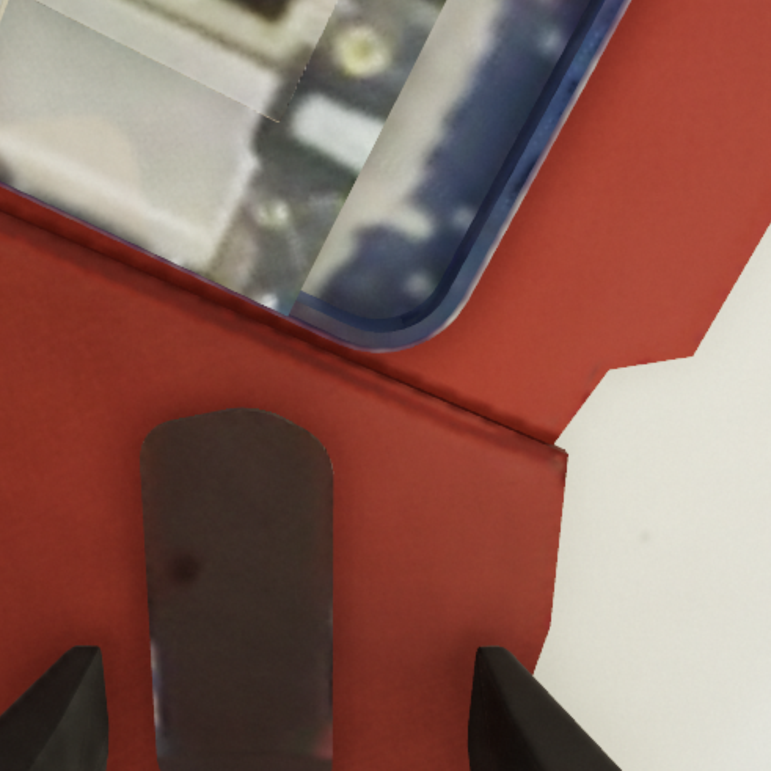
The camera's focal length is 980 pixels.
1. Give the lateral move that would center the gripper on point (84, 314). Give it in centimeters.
Maybe 2.0cm to the left.
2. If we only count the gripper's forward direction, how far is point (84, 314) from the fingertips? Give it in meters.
0.010m forward.
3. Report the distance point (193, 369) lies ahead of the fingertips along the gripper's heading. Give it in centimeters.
Around 0.9cm forward.
